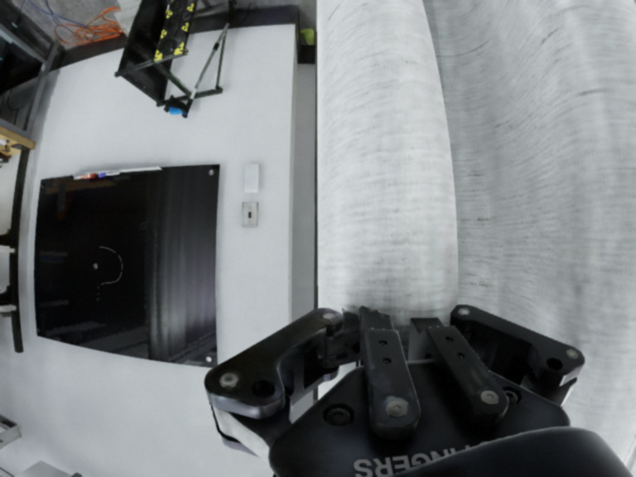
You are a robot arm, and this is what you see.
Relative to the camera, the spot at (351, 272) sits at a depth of 13.1 centimeters.
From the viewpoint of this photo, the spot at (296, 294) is 170.6 centimeters away.
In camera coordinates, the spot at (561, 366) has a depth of 7.9 centimeters.
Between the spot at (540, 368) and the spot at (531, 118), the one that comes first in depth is the spot at (540, 368).
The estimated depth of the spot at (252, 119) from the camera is 139.8 centimeters.
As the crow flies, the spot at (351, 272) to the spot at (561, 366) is 8.9 centimeters.
